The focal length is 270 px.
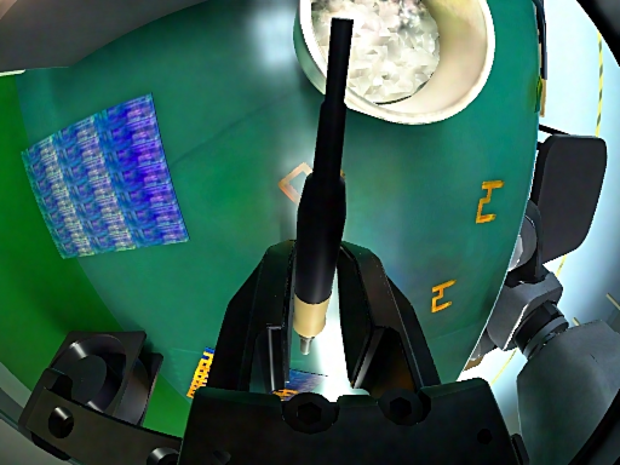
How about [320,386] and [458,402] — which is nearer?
[458,402]

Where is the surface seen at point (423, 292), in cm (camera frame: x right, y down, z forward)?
(9.8, 5.2, 21.6)

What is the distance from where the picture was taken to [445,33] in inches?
4.14

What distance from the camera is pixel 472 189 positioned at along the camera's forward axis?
0.171 meters

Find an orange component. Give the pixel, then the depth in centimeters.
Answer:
[287, 191], 15.8 centimeters

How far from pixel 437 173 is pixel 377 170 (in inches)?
1.73

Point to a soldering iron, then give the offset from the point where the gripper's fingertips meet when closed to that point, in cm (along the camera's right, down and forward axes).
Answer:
(322, 217), offset (0.1, -0.9, -3.0)

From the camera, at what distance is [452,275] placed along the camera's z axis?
211mm

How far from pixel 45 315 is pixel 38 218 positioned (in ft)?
0.479

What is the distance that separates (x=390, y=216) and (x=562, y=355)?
274 mm

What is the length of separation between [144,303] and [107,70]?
17.9 cm

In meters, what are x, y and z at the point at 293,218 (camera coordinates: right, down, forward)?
(-0.010, -0.009, 0.169)

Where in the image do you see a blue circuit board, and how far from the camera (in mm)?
[109,210], 149 mm

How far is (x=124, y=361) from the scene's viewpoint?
20.8 centimetres

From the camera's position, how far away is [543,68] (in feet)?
0.397

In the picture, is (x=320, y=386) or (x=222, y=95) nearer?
(x=222, y=95)

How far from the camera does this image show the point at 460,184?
16.8 cm

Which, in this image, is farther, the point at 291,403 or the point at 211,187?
the point at 211,187

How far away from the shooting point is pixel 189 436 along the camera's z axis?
0.019 metres

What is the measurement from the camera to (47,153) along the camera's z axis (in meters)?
0.120
